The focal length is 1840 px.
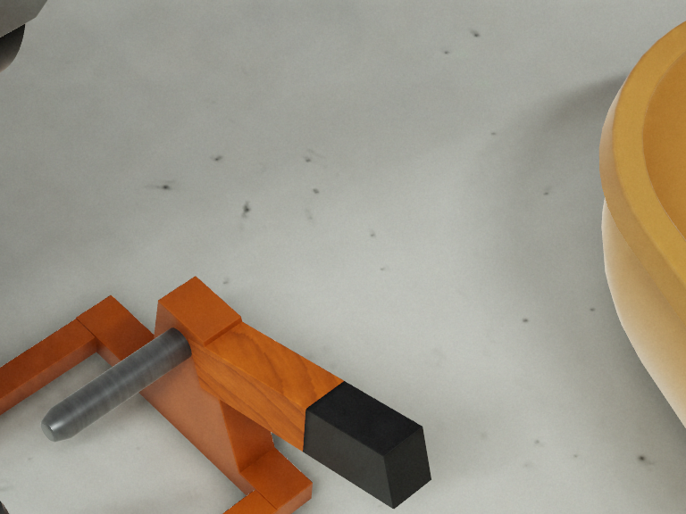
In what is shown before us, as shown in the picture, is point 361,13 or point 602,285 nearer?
point 602,285

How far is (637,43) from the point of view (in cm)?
48.0

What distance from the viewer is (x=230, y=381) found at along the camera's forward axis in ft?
1.18

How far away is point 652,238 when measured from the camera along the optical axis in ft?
1.14

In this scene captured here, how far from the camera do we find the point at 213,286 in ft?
1.37

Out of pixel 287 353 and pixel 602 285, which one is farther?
pixel 602 285

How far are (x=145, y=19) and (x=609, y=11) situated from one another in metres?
0.12

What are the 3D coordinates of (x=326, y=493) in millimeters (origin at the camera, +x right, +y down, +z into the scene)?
(-3, 49, 384)

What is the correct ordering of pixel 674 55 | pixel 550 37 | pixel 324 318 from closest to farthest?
pixel 674 55 → pixel 324 318 → pixel 550 37

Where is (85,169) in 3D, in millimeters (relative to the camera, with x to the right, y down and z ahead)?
(-61, -21, 440)

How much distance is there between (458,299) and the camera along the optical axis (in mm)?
420

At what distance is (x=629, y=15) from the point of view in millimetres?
487

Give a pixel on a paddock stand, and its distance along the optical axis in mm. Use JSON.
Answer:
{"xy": [207, 402], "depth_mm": 372}

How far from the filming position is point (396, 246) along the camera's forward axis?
429 millimetres

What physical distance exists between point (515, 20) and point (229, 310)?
0.509 ft

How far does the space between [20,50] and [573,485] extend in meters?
0.18

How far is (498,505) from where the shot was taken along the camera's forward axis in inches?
15.14

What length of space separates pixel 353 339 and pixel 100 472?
0.07 metres
